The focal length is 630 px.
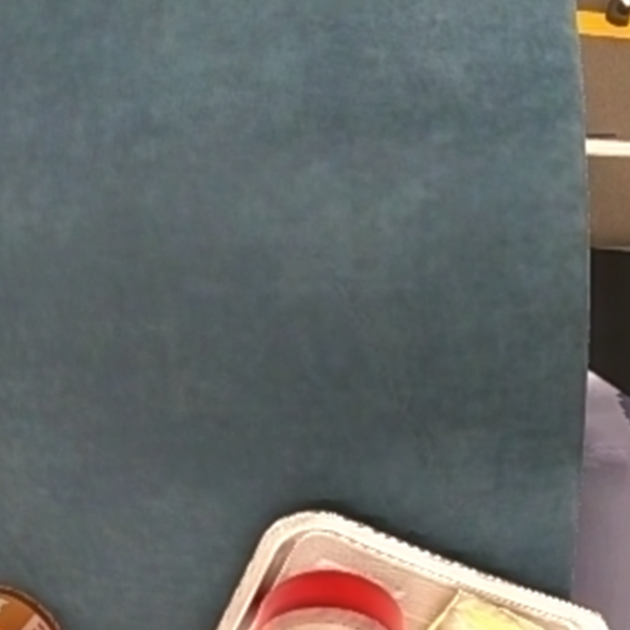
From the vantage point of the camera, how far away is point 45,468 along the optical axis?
0.406m

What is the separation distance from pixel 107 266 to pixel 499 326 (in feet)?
0.800

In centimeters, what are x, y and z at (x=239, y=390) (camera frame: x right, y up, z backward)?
(-4.7, -4.6, -38.5)

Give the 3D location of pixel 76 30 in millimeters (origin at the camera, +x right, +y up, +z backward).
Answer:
(-160, 183, -365)

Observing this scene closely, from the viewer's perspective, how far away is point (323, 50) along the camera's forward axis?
353mm

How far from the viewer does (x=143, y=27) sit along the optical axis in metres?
0.361

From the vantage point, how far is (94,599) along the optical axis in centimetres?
41.7

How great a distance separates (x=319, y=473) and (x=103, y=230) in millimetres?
203

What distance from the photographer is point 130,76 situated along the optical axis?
1.201 feet

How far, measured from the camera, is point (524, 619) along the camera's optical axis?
37.4cm

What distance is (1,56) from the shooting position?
0.372 meters

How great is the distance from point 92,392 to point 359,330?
179 mm

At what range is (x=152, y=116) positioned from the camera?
14.49 inches

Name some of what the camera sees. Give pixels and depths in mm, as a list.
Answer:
- red tape roll (323, 595): 361 mm

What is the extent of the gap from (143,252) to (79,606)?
0.270 meters
